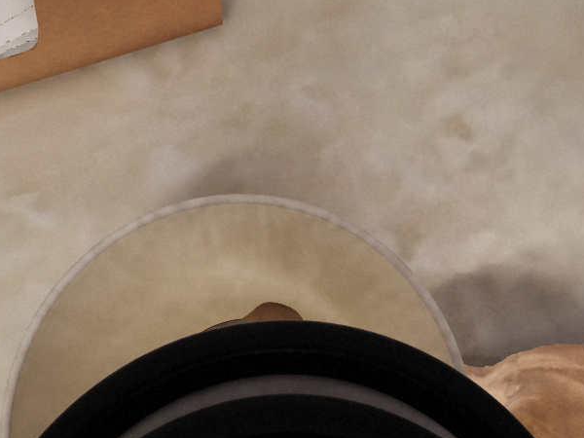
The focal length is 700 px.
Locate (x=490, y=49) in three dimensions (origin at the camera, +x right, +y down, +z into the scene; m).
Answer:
(0.077, -0.066, 0.273)

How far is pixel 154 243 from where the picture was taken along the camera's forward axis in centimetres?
14.8

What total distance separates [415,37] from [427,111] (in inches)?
1.21

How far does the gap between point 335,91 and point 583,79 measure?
9.7 cm

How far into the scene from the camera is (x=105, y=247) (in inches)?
5.36

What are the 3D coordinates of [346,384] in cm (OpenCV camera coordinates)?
(0.8, 2.3, 9.7)

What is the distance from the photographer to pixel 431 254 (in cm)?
25.3

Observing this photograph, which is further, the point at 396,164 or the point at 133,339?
the point at 396,164

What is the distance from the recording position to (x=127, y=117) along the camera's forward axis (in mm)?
259

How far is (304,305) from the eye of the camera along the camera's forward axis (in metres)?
0.202

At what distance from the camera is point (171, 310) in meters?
0.194

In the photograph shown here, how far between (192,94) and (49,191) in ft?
0.206

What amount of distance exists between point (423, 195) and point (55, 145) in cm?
13.6

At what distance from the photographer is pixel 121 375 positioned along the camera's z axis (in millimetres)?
97

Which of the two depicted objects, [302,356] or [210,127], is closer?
[302,356]

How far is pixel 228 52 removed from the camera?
267 millimetres

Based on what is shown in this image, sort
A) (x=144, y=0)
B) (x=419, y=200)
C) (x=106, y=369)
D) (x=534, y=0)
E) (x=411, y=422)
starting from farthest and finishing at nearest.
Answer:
1. (x=534, y=0)
2. (x=419, y=200)
3. (x=144, y=0)
4. (x=106, y=369)
5. (x=411, y=422)

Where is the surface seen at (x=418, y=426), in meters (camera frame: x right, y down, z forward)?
(0.015, 0.025, 0.084)

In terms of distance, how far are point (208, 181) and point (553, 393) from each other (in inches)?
5.30

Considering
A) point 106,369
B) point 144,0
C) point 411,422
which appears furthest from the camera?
point 144,0

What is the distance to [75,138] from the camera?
0.256 metres

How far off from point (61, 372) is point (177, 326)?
63 millimetres
